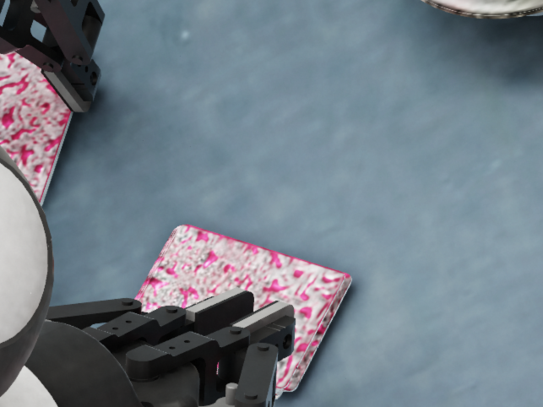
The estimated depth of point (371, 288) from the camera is 1.33m.
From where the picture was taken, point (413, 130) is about 1.37m away.
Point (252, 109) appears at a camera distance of 1.41m.
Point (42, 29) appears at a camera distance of 1.48m.
